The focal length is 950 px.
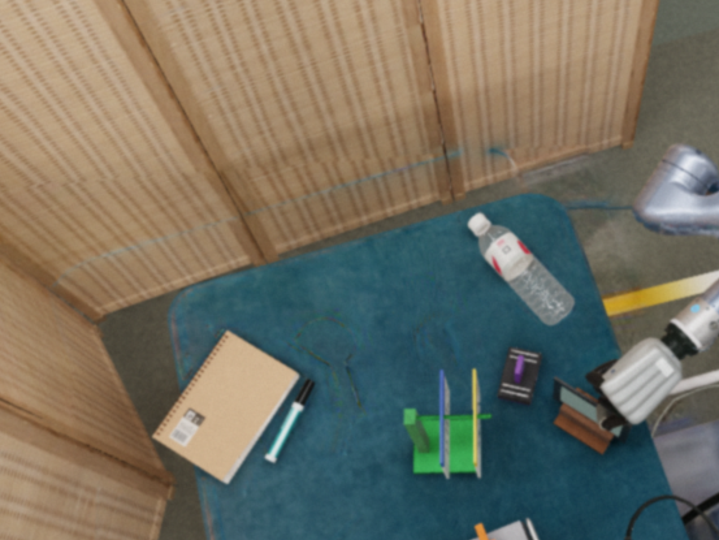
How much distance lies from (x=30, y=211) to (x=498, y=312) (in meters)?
1.028

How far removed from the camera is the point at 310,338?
1593mm

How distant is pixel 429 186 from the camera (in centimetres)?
238.9

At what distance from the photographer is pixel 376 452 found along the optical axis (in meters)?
1.497

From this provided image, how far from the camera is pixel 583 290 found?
1.542 meters

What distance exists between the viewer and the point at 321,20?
5.732 ft

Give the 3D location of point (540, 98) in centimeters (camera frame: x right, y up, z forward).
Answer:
(41.5, 39.2, 215.5)

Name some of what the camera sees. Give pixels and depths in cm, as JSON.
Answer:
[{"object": "brown wooden rack", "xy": [579, 420], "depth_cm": 142.3}, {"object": "dark grey rectangular block", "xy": [520, 376], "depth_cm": 146.0}, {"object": "clear plastic water bottle", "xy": [511, 249], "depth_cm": 152.6}, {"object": "brown spiral notebook", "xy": [232, 387], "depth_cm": 157.2}]

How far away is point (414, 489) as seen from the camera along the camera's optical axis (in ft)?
4.799

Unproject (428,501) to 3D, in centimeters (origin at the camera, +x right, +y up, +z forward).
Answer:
(10.7, -35.8, 145.2)

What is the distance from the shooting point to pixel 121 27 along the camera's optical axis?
1.634 meters

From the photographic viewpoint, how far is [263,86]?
187.0cm

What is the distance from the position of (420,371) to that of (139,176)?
2.666 ft

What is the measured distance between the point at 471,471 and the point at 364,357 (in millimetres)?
262

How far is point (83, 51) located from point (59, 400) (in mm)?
675
